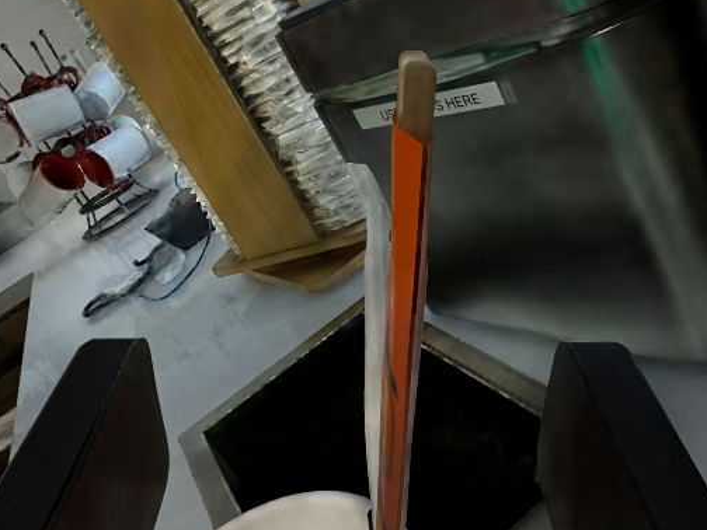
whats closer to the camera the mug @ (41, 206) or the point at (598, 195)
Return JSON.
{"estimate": "point at (598, 195)"}
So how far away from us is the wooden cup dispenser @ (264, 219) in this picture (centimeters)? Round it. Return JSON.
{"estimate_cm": 61}
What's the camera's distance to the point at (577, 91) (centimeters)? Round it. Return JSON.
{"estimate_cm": 26}
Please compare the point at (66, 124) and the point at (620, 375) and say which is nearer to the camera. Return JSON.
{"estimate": "point at (620, 375)"}
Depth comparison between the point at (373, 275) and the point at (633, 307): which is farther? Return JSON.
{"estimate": "point at (633, 307)"}
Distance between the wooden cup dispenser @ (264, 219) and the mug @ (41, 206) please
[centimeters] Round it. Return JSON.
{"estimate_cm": 85}
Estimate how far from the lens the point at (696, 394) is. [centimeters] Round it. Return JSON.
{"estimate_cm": 30}
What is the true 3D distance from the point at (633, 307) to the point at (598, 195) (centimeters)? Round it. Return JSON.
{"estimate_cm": 6}
